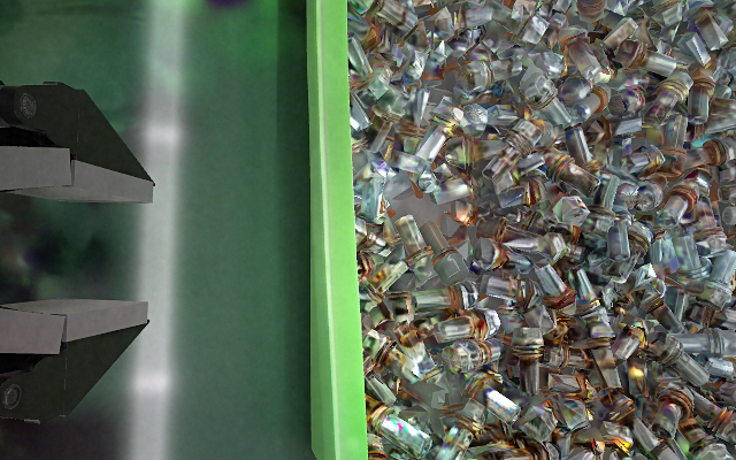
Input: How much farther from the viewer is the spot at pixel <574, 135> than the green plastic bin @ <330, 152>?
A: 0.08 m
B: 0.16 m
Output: A
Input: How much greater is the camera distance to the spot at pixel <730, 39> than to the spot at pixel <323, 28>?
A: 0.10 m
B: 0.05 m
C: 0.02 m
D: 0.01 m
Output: A
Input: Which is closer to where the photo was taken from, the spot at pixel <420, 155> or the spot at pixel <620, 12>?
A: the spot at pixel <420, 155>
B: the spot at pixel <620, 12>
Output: A
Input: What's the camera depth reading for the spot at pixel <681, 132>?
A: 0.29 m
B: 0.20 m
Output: A
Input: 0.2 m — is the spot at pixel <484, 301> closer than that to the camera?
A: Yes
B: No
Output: B
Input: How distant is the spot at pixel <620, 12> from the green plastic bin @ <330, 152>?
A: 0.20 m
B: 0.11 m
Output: A
